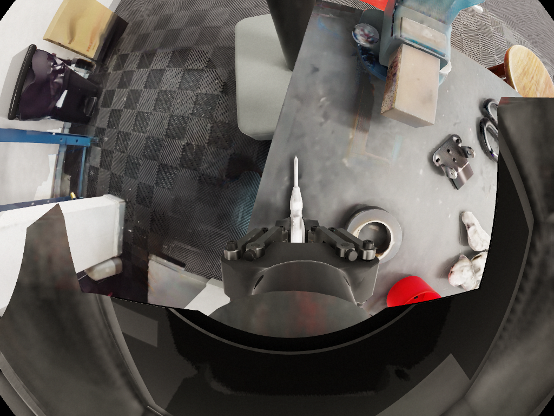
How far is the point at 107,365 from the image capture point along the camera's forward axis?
14 mm

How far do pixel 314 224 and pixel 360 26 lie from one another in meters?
0.220

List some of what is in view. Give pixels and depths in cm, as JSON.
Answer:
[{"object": "scissors", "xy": [485, 123], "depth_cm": 17.8}, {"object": "black bin", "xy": [48, 93], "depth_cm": 77.2}, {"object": "cardboard box", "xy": [90, 41], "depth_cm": 94.9}, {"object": "grey tape roll", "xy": [368, 212], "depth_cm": 21.0}]

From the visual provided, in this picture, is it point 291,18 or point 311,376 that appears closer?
point 311,376

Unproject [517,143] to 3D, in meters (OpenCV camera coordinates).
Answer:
(0.019, -0.005, 0.010)

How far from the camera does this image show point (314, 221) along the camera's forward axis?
19.9cm

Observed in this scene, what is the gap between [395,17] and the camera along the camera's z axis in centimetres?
13.3

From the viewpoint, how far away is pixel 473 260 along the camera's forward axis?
20.2cm

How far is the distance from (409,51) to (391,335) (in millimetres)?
218

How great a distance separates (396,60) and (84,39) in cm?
193.7

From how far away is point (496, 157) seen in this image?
18.1cm

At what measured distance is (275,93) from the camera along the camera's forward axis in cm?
83.7

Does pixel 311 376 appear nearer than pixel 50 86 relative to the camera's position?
Yes

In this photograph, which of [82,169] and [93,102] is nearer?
[93,102]

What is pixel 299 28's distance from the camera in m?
0.486

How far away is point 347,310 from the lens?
4.9cm

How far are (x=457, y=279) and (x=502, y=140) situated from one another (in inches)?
11.00

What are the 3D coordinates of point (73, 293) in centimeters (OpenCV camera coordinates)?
(-1.6, 0.7, 1.2)
